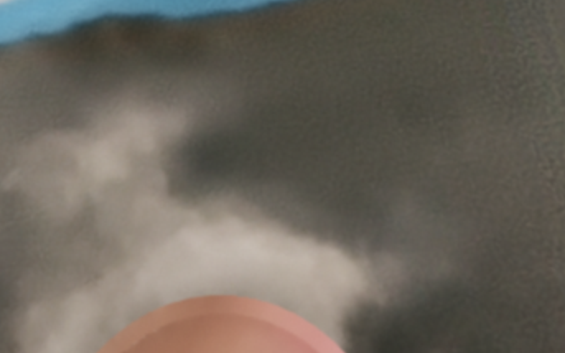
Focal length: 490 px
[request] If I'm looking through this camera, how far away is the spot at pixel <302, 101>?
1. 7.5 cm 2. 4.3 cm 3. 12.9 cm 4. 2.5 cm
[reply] 3
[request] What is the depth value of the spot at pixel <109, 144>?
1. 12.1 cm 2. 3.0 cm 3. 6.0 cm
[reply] 1
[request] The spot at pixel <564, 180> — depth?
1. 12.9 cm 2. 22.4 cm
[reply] 1
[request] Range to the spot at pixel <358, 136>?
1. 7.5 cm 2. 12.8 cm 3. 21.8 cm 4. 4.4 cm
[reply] 2
